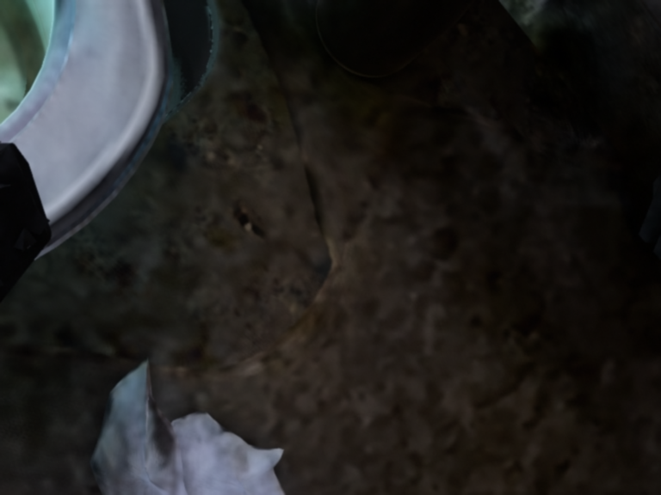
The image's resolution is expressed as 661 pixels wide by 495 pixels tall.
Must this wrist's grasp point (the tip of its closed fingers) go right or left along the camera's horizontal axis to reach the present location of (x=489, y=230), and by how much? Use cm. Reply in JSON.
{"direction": "right", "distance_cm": 9.5}

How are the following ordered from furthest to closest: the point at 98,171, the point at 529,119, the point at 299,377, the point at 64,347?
1. the point at 529,119
2. the point at 299,377
3. the point at 64,347
4. the point at 98,171

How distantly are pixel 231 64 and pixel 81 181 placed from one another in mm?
162

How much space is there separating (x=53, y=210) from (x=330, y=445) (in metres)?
0.205

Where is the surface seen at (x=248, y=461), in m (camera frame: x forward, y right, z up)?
(0.249, -0.040, -0.105)

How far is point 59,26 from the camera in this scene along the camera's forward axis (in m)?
0.133

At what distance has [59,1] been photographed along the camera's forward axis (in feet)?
0.436

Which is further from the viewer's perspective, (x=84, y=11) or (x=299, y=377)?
(x=299, y=377)

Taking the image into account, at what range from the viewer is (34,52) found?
1.125 feet

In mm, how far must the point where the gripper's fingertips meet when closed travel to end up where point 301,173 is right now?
215

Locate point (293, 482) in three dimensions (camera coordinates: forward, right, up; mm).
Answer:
(273, -20, -126)

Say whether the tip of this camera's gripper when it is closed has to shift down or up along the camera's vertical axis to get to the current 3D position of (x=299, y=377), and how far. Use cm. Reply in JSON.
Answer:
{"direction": "down", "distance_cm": 7.9}

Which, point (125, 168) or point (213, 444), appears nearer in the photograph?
point (125, 168)

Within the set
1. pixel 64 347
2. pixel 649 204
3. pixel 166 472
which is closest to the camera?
pixel 166 472

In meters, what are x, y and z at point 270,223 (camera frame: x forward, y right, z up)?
(0.273, -0.032, 0.013)

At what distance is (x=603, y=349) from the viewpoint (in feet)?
1.102

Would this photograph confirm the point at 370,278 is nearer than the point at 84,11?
No

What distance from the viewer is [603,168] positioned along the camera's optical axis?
0.340 meters

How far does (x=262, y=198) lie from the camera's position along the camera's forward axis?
0.892 ft

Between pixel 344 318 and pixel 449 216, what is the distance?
0.089 metres

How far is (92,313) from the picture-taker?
0.246m

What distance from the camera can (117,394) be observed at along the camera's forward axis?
230 mm

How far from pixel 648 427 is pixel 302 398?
0.804 ft

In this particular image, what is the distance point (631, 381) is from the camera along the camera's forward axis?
34.2 centimetres

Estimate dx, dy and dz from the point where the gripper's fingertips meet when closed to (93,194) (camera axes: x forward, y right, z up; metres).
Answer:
(0.063, -0.063, 0.005)

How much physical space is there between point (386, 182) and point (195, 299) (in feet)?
0.409

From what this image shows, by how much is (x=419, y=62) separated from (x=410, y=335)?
162mm
